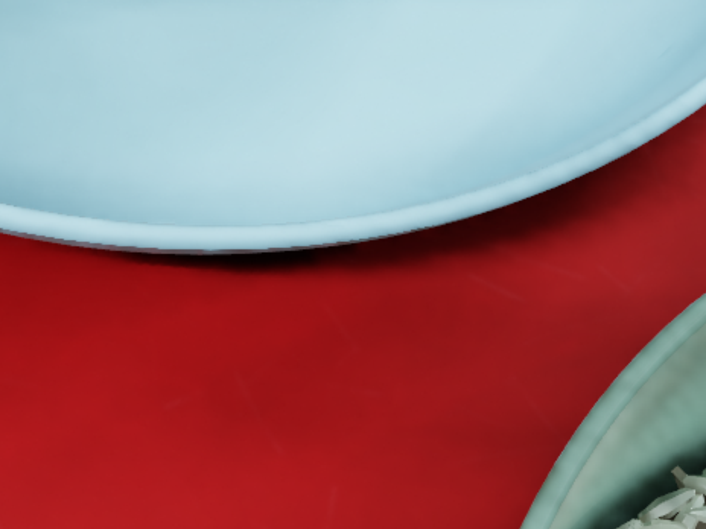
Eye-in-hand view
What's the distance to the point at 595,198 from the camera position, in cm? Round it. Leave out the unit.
16
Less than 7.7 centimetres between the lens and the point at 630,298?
no
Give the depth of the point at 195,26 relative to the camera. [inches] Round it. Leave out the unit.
6
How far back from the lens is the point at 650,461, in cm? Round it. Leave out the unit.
14
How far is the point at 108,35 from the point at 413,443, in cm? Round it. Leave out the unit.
6
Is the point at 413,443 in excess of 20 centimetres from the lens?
no
